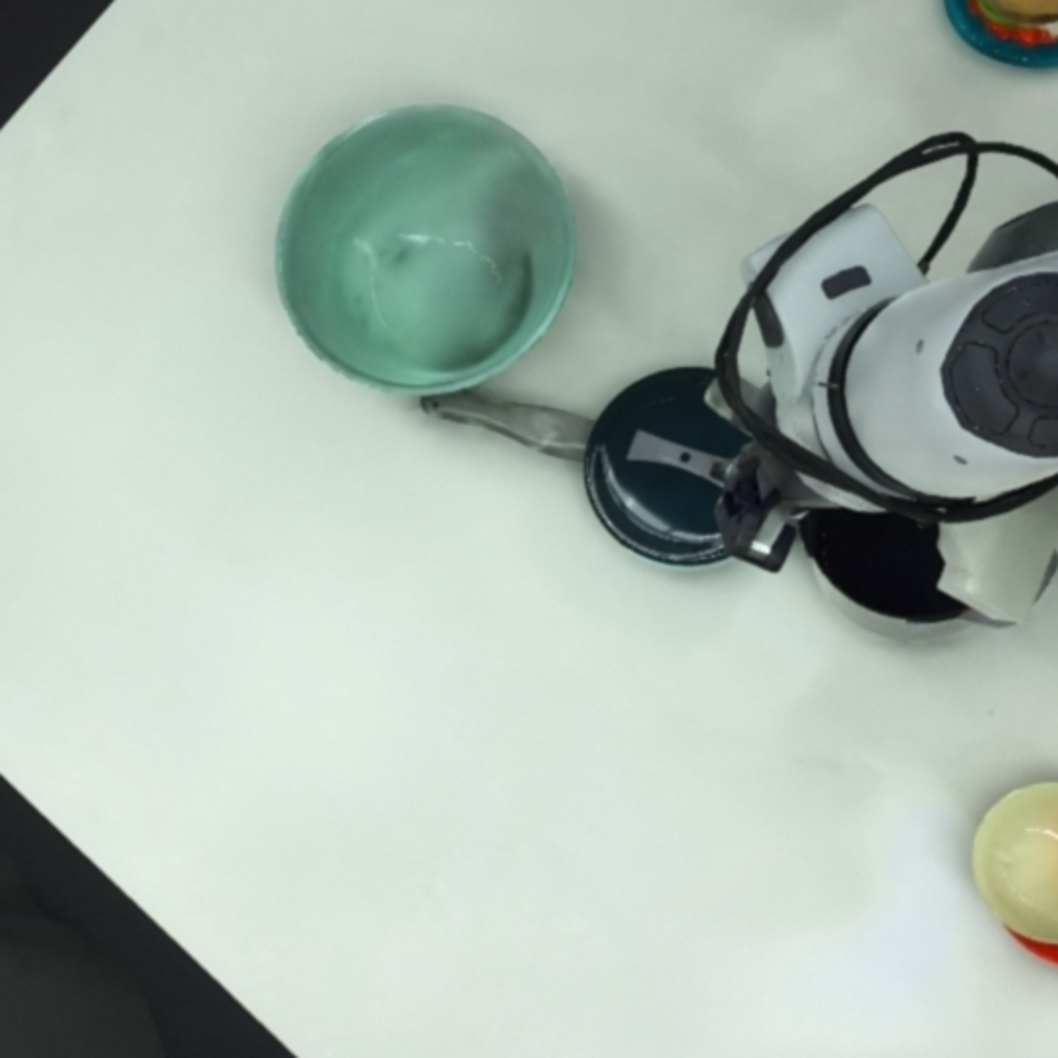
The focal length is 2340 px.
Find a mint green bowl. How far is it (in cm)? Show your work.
Pixel: (400, 280)
Endpoints: (276, 250), (576, 250)
Size in pixels = 576 - 276 = 300 px
Actual size ≈ 16.7 cm
Depth = focal length · actual size / size in pixels = 2340 · 16.7 / 300 = 130.3 cm
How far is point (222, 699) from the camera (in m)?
1.361
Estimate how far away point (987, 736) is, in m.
1.258
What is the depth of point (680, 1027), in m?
1.267
